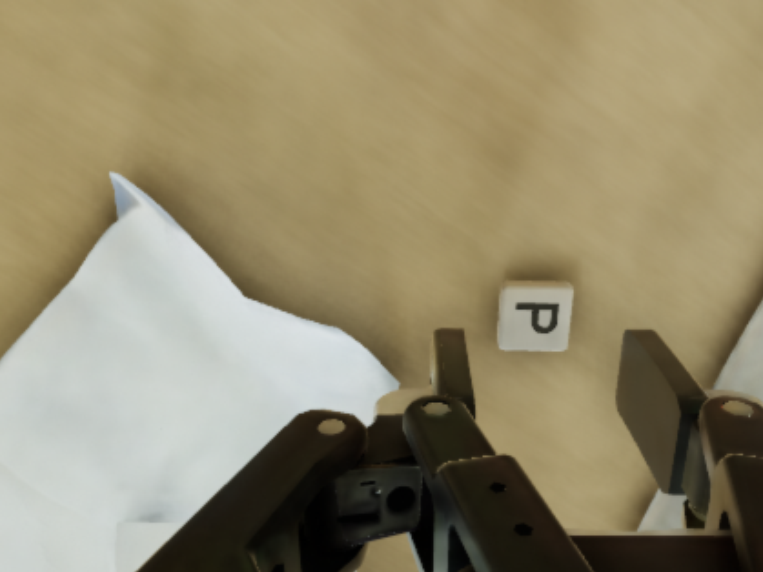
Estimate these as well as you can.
the tile near (530, 306) measured width	1.9 centimetres
the tile near (530, 306) distance to camera	18.3 centimetres
